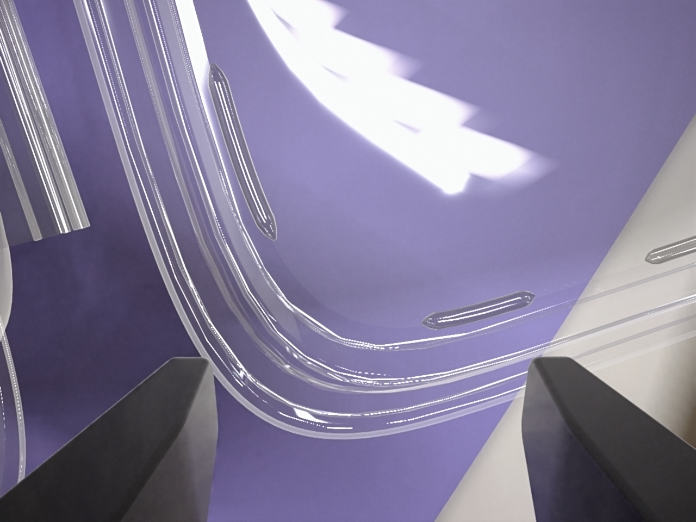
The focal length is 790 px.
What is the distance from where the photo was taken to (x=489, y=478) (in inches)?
7.65

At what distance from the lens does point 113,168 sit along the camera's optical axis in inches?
6.54

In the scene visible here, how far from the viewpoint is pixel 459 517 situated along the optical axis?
196 mm

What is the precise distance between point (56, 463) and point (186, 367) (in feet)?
0.063

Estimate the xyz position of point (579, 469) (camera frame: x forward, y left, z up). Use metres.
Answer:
(0.067, -0.020, -0.018)

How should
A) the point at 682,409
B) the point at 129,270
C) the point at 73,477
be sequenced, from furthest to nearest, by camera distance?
1. the point at 682,409
2. the point at 129,270
3. the point at 73,477

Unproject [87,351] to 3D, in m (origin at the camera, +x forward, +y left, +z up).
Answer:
(0.175, 0.057, -0.020)

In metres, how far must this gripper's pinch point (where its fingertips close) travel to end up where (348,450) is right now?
0.104

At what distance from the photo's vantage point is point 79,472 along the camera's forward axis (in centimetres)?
6.1

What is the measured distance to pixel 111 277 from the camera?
0.171 meters

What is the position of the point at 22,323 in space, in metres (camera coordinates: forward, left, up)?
(0.172, 0.071, -0.013)

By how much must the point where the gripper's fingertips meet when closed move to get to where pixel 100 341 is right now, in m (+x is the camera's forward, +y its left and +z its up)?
(0.088, 0.057, -0.003)

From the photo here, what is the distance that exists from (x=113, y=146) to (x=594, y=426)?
0.412ft

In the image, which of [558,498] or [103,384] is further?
[103,384]

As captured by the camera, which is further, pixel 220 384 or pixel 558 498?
pixel 220 384

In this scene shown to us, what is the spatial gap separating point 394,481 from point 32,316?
0.091 m

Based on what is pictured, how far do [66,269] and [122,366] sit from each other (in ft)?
0.081

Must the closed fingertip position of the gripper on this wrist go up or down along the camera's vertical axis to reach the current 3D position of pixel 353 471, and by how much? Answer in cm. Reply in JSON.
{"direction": "down", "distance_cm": 3.5}

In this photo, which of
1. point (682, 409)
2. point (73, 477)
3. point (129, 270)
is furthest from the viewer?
point (682, 409)

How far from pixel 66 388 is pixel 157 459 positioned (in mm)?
123

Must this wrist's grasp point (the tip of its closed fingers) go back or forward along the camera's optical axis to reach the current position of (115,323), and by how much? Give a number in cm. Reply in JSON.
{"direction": "forward", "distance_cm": 8.7}

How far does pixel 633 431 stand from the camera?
67 mm

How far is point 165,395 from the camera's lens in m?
0.074

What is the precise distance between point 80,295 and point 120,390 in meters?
0.023

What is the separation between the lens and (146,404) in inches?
2.83

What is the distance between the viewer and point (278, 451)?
0.185m
